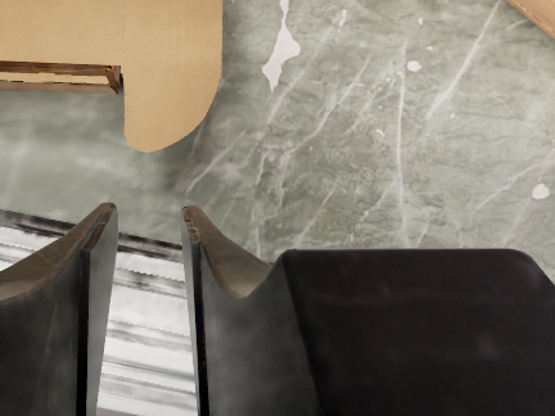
The depth of pixel (213, 36) is 19 cm.
Measured from the camera, the farther of pixel (465, 138) and pixel (216, 95) is pixel (465, 138).
Comparing how far pixel (437, 96) and pixel (161, 302) are from the camera, the nearer is pixel (161, 302).
Measured from the camera, pixel (49, 197) is 22 cm away.
Measured point to point, pixel (233, 402) and pixel (437, 96) are 25 cm apart.
The segment joining pixel (161, 302) and pixel (465, 138) has a length of 21 cm.
